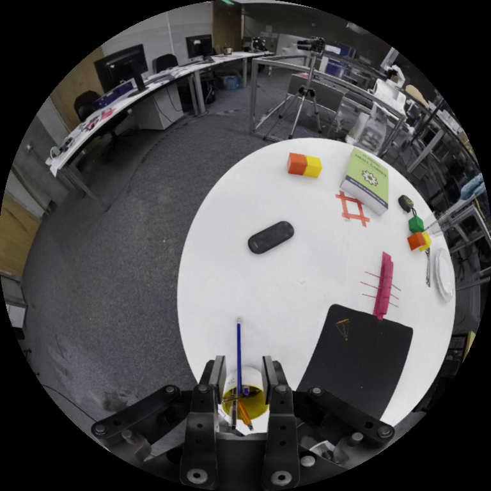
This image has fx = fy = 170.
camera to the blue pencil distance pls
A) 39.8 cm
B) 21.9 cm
B) 21.9 cm
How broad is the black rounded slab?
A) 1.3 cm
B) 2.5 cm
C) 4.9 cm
C) 4.9 cm
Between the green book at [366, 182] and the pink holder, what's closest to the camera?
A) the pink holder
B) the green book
A) the pink holder
